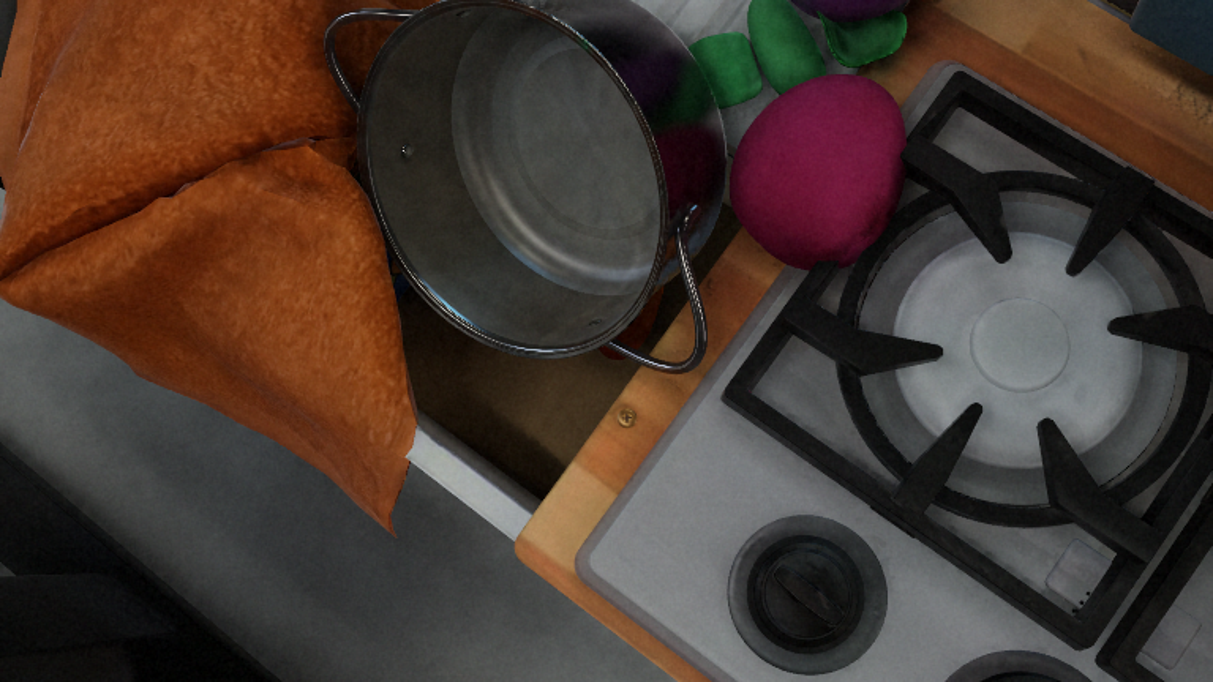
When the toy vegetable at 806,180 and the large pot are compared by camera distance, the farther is the large pot.
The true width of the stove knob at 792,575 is 37 millimeters.
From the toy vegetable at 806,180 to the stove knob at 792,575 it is 126 millimeters.
